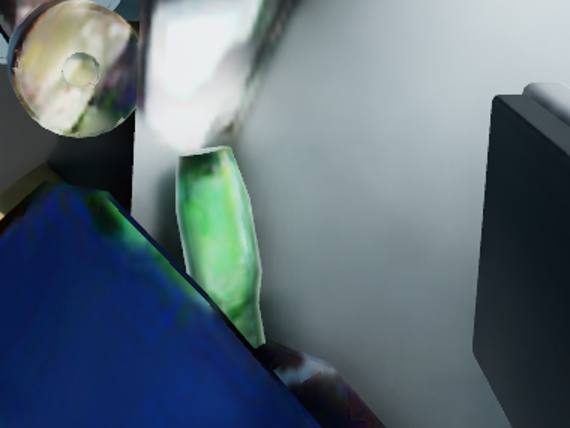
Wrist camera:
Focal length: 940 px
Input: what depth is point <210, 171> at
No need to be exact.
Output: roughly 13cm
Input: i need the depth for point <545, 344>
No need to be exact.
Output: roughly 8cm
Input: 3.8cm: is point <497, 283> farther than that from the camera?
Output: yes
